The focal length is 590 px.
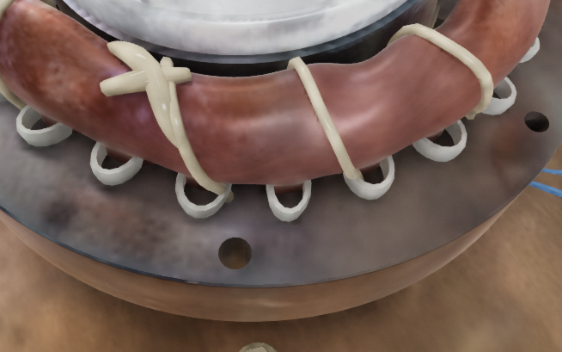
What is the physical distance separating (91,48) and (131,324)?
2.96 inches

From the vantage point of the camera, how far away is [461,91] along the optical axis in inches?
3.43

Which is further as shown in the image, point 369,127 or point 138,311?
point 138,311

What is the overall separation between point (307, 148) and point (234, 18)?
0.068 feet

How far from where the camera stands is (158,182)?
9.5 centimetres

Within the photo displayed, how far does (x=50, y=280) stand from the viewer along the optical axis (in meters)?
0.14

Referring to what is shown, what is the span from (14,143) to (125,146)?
24 millimetres

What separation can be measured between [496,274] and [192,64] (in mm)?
92

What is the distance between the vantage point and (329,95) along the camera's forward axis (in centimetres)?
8.1

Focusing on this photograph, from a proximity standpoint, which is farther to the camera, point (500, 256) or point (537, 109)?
point (500, 256)

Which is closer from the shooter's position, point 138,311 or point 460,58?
point 460,58

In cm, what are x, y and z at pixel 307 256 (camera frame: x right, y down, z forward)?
(0.4, 1.2, 9.1)

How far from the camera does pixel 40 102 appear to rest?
87 millimetres

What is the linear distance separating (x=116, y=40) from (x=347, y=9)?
0.04 metres

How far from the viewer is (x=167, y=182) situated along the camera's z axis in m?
0.10

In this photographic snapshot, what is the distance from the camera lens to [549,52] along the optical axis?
113 mm

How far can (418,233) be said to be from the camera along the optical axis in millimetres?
94

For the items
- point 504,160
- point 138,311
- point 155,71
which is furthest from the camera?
point 138,311

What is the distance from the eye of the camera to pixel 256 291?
0.294ft

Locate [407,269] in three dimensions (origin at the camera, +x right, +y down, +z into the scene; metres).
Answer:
(0.021, 0.015, 0.097)

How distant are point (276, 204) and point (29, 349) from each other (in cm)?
7.9

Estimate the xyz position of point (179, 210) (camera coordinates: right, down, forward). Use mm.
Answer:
(-16, 5, 93)

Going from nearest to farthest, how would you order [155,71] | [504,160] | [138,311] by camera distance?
[155,71]
[504,160]
[138,311]
